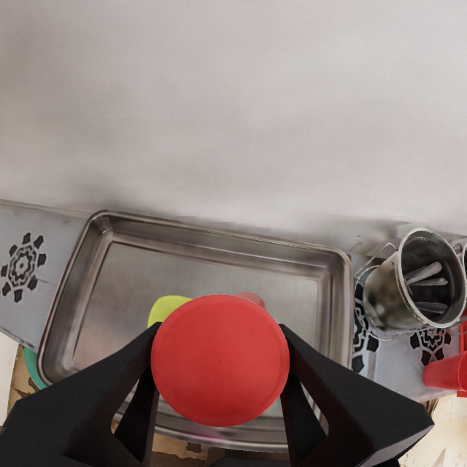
**What's the remaining forward stroke to the steel pot seen at column 387, row 290? Give it in centimeters. Round it. Don't use digits.**
Sixteen centimetres

**Left/right offset of the cutlery seen at column 433, row 306 with respect to the end effector? Give it in centimeters. Round it. Don't use digits.**
Right thirty-four centimetres

**Am I to the right of the steel pot seen at column 387, row 290, meaning I should slide left? Write 1 for yes and 0 for no.**
0

**What forward distance along the gripper's axis separates the fingertips from the cutlery seen at column 433, row 306? Give it in centimeters. Round it. Don't use digits.**
Thirteen centimetres

